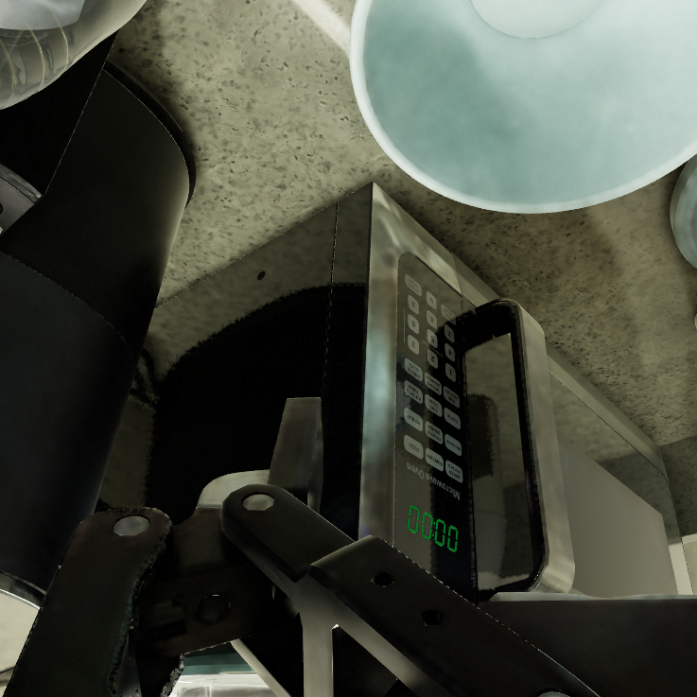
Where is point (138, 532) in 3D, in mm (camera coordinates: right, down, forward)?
(-31, 27, 110)

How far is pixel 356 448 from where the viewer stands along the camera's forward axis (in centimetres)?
37.1

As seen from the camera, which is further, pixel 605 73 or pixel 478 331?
pixel 478 331

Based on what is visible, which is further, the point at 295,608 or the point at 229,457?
the point at 229,457

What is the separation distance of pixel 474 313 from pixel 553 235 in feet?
0.275

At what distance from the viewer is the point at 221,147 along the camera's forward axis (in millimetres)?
472

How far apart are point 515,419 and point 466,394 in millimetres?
61

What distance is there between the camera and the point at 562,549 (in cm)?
39.7

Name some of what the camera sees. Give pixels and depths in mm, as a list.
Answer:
- blue bowl (548,60): 396 mm

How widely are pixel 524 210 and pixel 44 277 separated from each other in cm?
24.0

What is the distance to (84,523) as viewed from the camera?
0.112 meters

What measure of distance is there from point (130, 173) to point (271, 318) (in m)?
0.126

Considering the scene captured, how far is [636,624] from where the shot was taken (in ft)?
0.310

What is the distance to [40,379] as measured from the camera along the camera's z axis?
1.058 feet

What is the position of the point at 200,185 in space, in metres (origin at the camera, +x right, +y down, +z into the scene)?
(-0.098, -0.108, 0.500)

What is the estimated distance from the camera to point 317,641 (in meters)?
0.099

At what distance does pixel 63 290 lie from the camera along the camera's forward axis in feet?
1.136

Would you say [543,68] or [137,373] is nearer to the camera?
[543,68]
